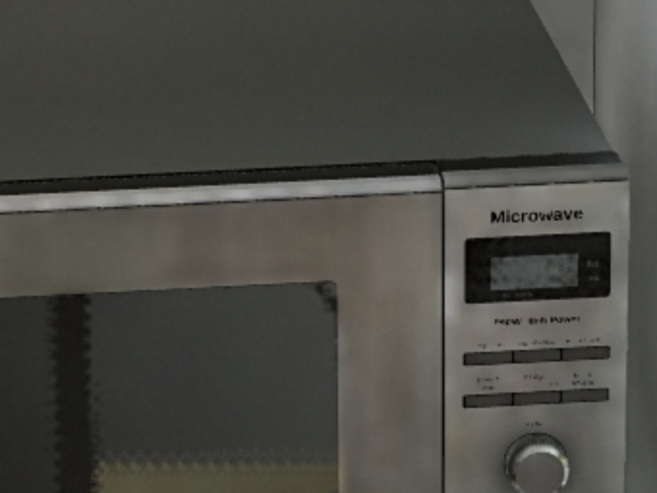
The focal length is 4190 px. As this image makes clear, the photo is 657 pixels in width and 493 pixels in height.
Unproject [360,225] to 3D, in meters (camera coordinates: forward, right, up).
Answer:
(1.917, 0.015, 0.010)

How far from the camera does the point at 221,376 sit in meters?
1.934

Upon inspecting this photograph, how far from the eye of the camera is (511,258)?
1.931 meters

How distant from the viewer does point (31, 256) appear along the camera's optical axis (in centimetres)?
190.4

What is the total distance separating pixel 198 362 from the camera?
193.1 centimetres

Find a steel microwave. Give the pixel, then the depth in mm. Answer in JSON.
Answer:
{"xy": [145, 219], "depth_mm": 1904}

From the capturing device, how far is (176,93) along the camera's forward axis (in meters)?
2.039

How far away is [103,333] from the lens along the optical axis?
1920 millimetres

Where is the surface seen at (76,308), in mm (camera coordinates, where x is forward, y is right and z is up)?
(1915, -115, -28)

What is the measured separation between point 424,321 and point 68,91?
9.04 inches

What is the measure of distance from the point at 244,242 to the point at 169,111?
0.125 metres

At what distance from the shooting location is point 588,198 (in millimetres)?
1925

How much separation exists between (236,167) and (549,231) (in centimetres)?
14.7

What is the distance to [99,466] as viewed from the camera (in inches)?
76.50
